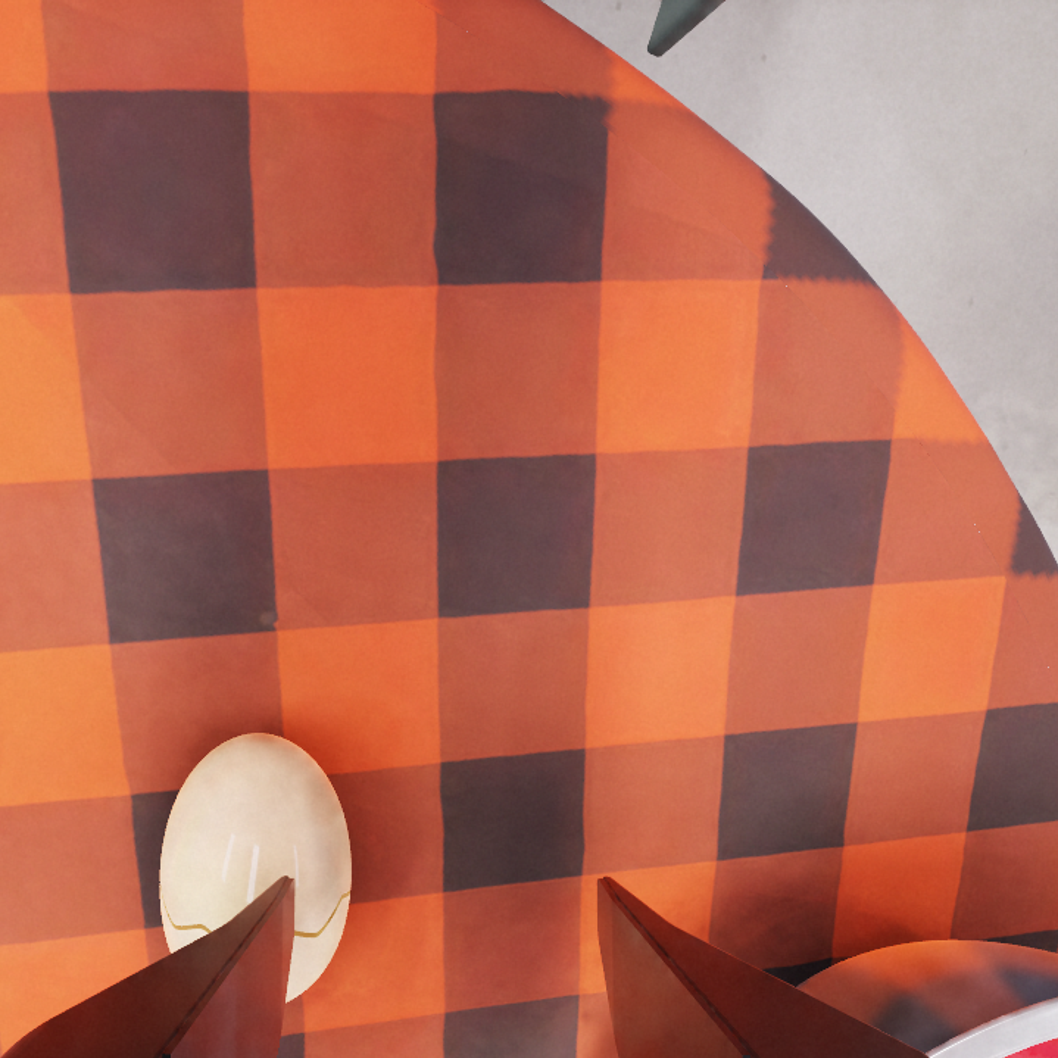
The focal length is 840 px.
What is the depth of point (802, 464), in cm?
21.8
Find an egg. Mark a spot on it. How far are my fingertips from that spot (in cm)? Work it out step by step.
Where the fingertips would meet: at (446, 908), depth: about 16.7 cm
Egg: at (249, 790), depth: about 18.0 cm
Forward = object depth - fingertip depth = 18.0 - 16.7 = 1.3 cm
Right of the fingertips: about -4.2 cm
Down from the fingertips: about -2.0 cm
Total distance = sqrt(forward^2 + right^2 + down^2) = sqrt(1.3^2 + (-4.2)^2 + (-2.0)^2) = 4.8 cm
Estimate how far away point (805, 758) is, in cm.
24.0
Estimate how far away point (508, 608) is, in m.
0.217
